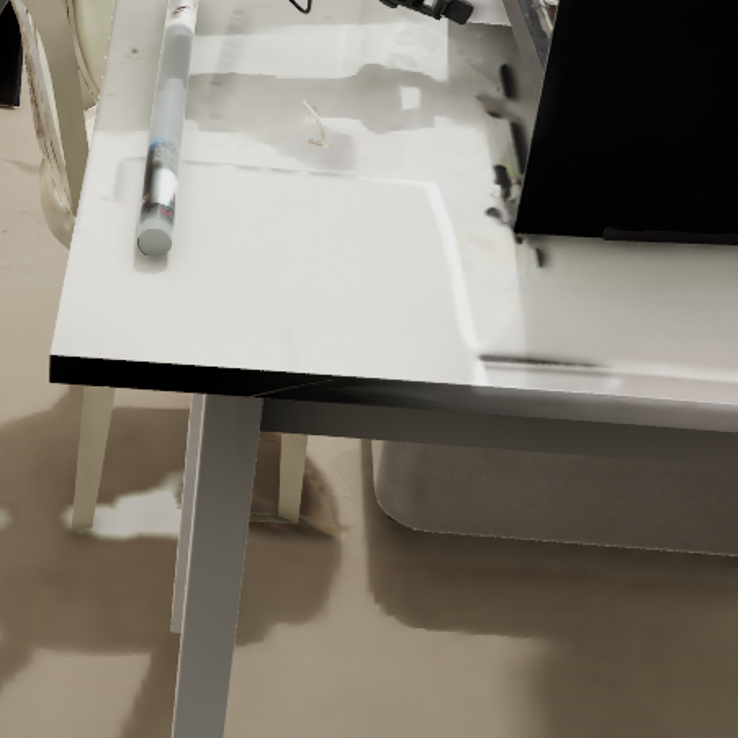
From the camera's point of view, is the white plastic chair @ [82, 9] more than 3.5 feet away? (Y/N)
Y
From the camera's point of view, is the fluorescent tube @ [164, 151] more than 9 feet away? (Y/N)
N
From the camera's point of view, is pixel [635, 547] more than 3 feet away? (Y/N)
Y
